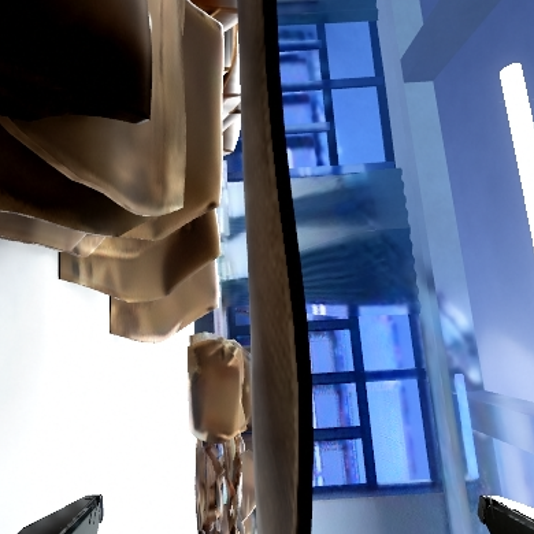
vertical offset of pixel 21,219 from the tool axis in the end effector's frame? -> Move 37 millimetres up.
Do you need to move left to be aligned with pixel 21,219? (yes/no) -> Yes
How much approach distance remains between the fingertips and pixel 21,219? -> I'd say 276 millimetres.
